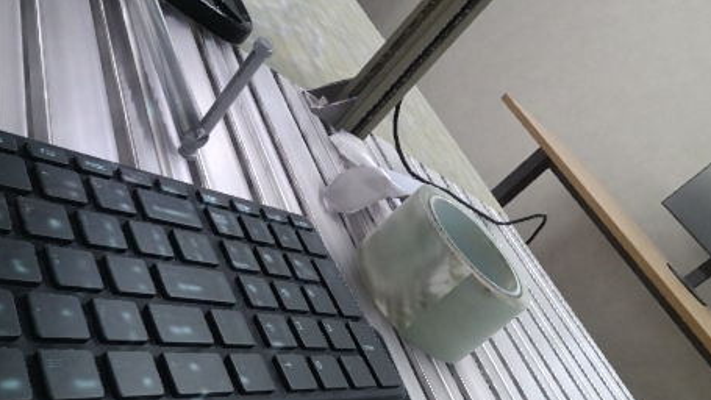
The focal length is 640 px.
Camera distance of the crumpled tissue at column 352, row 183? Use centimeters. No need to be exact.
43 cm
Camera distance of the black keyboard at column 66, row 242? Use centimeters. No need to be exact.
20 cm
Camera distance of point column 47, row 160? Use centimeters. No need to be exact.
22 cm
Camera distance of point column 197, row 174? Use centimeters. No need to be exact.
35 cm
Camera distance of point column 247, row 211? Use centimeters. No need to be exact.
29 cm
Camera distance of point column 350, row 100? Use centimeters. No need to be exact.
54 cm
